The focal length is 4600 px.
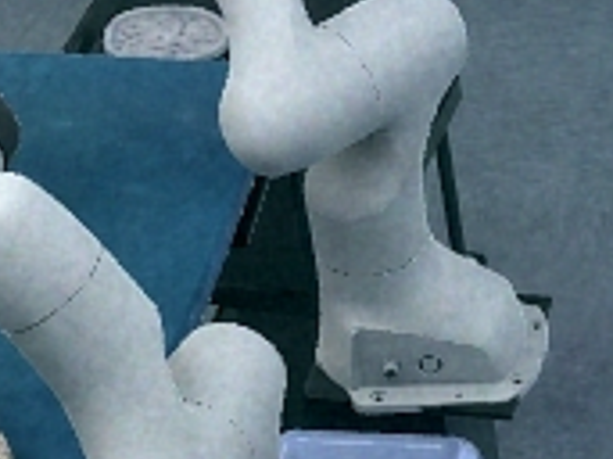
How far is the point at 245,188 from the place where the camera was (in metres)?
4.702

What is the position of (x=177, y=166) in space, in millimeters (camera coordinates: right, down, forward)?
(-133, -64, 4726)

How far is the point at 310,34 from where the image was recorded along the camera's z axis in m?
4.204

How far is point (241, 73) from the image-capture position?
4198 mm

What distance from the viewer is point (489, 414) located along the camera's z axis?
4.365 metres

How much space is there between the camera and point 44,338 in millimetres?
3783

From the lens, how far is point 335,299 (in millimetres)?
4372

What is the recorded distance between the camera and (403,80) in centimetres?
422.2

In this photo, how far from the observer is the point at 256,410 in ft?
12.738

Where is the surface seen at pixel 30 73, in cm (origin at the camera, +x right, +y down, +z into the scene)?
(-29.4, -16.6, 488.3)

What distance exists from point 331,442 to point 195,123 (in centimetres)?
56.4

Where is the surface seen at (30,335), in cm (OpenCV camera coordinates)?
(-22.7, 8.7, 378.4)

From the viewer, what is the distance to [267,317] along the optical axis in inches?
218.88
